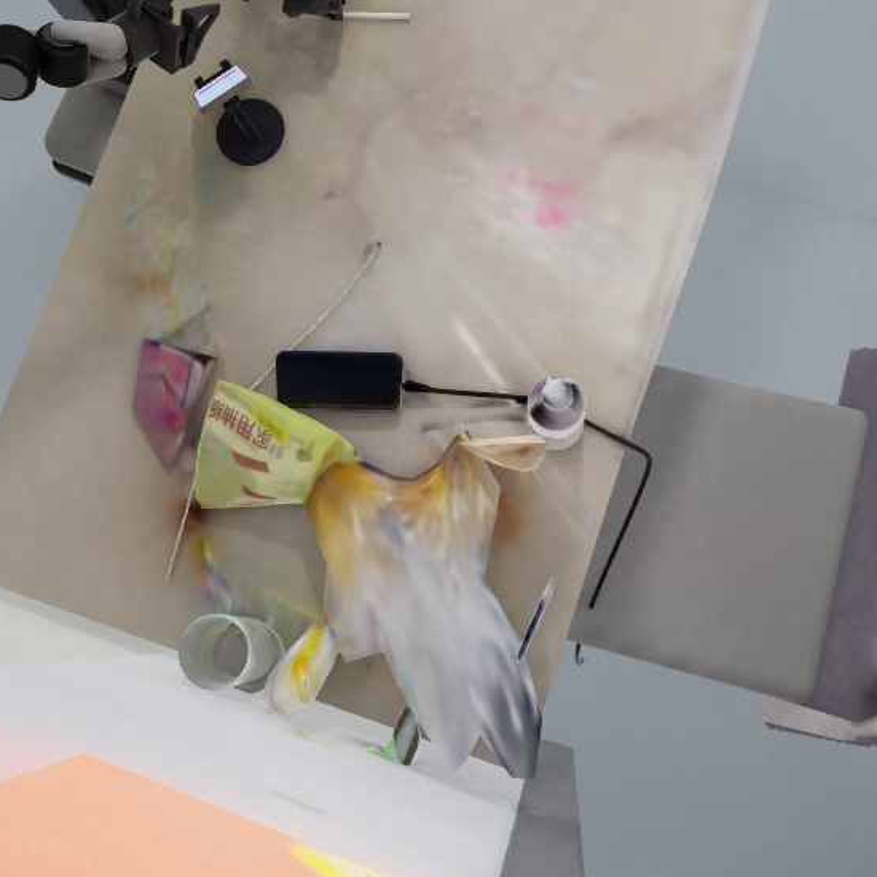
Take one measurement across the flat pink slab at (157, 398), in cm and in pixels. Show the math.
Physical size ≈ 9.2 cm
Edges: (135, 389), (195, 414)
Size in the image = √((195 − 135)² + (414 − 389)²) = 65 px
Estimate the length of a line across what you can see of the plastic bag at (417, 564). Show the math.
Physical size ≈ 43.5 cm
Edges: (352, 456), (537, 764)
Size in the image = √((537 − 352)² + (764 − 456)²) = 359 px
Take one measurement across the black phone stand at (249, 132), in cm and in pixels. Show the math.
Physical size ≈ 9.8 cm
Edges: (243, 165), (257, 98)
Size in the image = √((257 − 243)² + (165 − 98)²) = 68 px
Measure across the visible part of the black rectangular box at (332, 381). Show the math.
Physical size ≈ 16.6 cm
Edges: (276, 380), (401, 383)
Size in the image = √((401 − 276)² + (383 − 380)²) = 125 px
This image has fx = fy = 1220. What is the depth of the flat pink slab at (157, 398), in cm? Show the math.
Distance from the camera = focal length × physical size ÷ size in the image = 1220 × 9.2 ÷ 65 = 172.7 cm
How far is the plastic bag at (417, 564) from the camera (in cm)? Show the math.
Distance from the camera = focal length × physical size ÷ size in the image = 1220 × 43.5 ÷ 359 = 147.8 cm
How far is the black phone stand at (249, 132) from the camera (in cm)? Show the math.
Distance from the camera = focal length × physical size ÷ size in the image = 1220 × 9.8 ÷ 68 = 175.8 cm
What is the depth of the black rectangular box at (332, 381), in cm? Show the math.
Distance from the camera = focal length × physical size ÷ size in the image = 1220 × 16.6 ÷ 125 = 162.0 cm
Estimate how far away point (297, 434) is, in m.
1.55
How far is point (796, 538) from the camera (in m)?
1.77
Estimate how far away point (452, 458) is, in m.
1.51
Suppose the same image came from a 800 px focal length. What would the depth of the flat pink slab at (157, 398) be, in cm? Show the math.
Distance from the camera = focal length × physical size ÷ size in the image = 800 × 9.2 ÷ 65 = 113.2 cm
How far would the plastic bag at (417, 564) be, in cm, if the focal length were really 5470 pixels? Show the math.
Distance from the camera = focal length × physical size ÷ size in the image = 5470 × 43.5 ÷ 359 = 662.8 cm
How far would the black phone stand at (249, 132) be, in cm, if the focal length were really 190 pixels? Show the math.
Distance from the camera = focal length × physical size ÷ size in the image = 190 × 9.8 ÷ 68 = 27.4 cm
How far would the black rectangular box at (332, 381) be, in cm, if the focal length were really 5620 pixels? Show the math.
Distance from the camera = focal length × physical size ÷ size in the image = 5620 × 16.6 ÷ 125 = 746.3 cm
